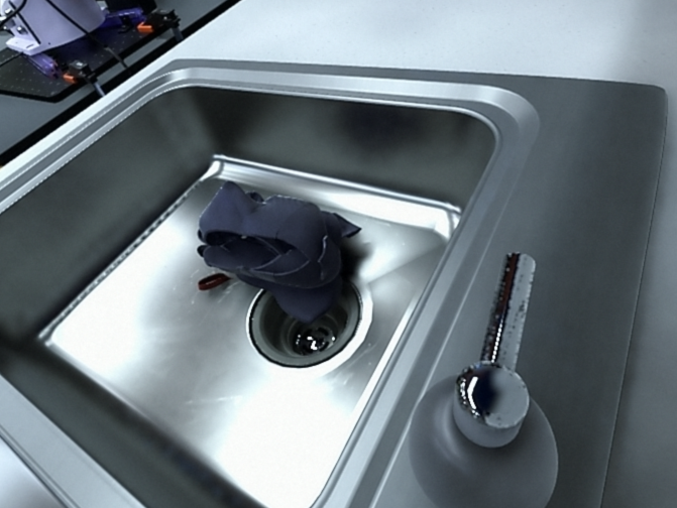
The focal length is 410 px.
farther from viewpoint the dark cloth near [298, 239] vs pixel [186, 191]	Pixel [186, 191]
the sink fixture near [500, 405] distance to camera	127 millimetres
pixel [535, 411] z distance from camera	153 millimetres
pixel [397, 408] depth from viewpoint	203 millimetres
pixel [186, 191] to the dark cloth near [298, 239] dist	287 millimetres
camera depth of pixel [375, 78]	408 millimetres
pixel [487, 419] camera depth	126 millimetres
